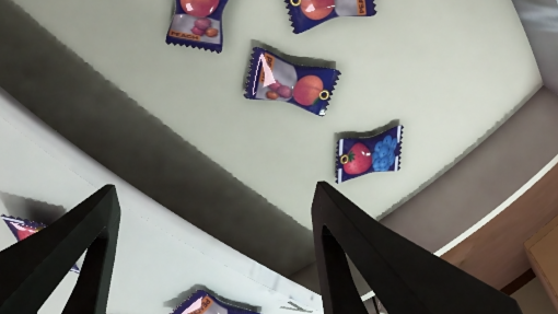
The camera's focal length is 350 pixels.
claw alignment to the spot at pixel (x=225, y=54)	right by 3 mm, then up by 3 mm
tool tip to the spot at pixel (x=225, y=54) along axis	126 mm
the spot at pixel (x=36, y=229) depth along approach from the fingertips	20 mm
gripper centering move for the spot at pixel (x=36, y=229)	left by 95 mm, then down by 46 mm
